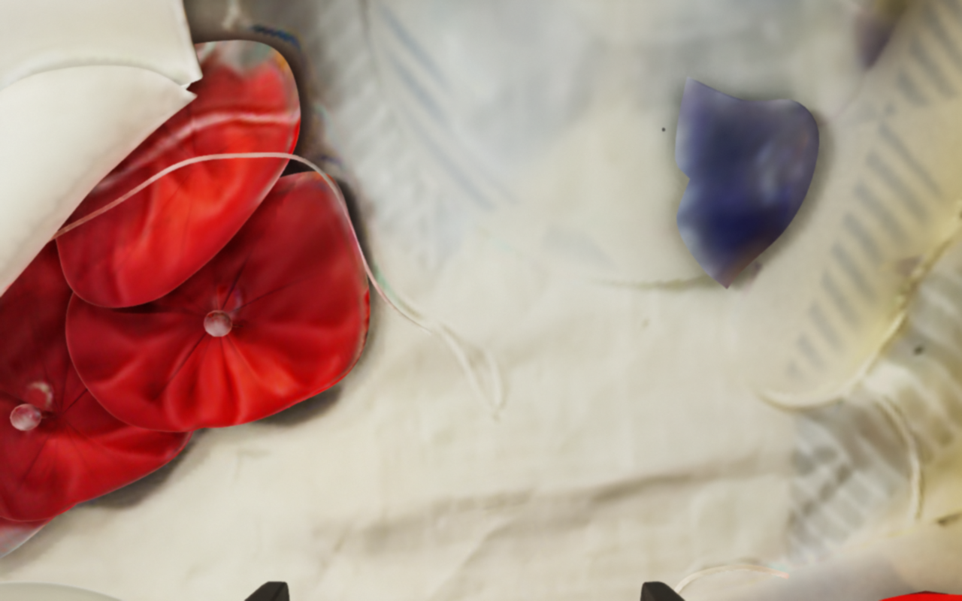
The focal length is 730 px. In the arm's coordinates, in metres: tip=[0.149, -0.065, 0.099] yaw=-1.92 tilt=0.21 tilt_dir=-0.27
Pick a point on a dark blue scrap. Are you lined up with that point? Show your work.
Dark blue scrap: at (750, 168)
Spot straight below the gripper: (471, 423)
Offset right in the picture ≈ 0.064 m
Offset up in the picture ≈ 0.065 m
Picture right, in the arm's axes = (cos(yaw), sin(yaw)) = (cos(-1.92), sin(-1.92)) = (-0.342, -0.940)
Picture up, in the arm's axes = (-sin(yaw), cos(yaw)) = (0.940, -0.342)
Move = offset right · picture right + offset up · picture up = 0.064 · (-0.342, -0.940) + 0.065 · (0.940, -0.342) = (0.039, -0.082) m
New position = tip + move = (0.149, -0.065) + (0.039, -0.082) = (0.188, -0.147) m
Distance to move = √(0.039² + (-0.082)²) = 0.091 m
Lined up (within 0.02 m)? 0.091 ≥ 0.02, so no
